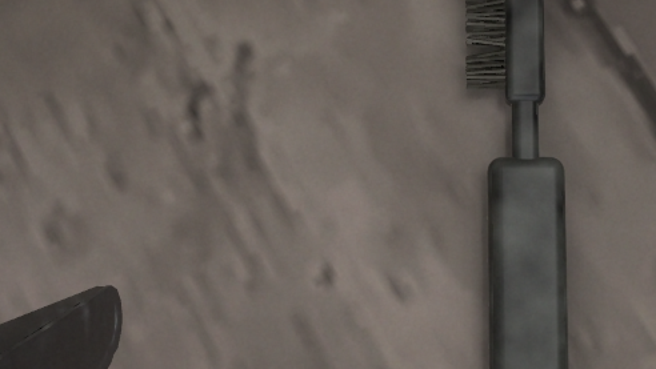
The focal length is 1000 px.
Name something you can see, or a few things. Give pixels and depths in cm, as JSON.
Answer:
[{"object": "small dark grey brush", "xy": [519, 240], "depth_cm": 21.5}]

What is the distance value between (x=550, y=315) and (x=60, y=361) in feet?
0.423

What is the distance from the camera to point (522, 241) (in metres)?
0.214

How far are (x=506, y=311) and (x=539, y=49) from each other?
5.8 centimetres

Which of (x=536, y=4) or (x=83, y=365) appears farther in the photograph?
(x=536, y=4)

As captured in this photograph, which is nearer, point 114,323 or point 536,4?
point 114,323

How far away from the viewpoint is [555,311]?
0.693 feet

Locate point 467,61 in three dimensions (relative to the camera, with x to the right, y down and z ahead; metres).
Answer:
(0.031, -0.027, 0.223)

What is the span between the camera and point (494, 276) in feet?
0.704

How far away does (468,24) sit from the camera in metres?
0.225

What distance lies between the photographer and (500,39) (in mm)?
224

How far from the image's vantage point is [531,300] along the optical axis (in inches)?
8.35

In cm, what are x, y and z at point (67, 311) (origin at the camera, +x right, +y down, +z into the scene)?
(-2.8, 1.4, 11.0)

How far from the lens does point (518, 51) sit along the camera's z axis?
222 millimetres

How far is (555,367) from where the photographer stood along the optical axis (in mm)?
209
